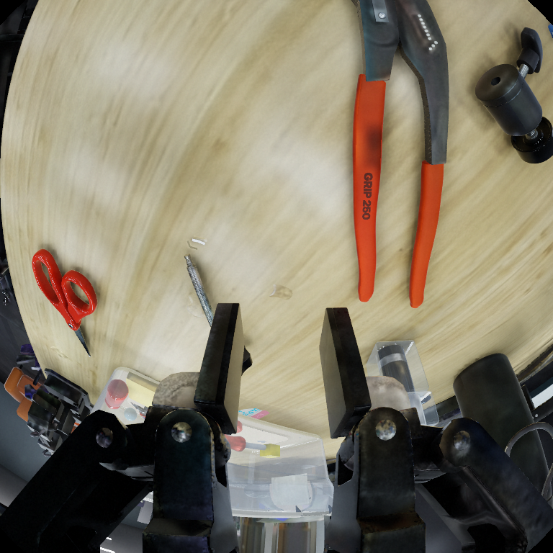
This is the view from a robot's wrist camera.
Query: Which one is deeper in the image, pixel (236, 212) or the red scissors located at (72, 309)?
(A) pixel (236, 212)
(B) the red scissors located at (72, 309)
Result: B
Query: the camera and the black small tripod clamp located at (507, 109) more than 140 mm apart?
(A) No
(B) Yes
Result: A
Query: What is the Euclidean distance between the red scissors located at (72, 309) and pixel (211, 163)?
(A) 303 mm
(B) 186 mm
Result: B
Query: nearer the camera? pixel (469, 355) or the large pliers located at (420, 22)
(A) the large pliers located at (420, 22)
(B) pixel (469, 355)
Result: A
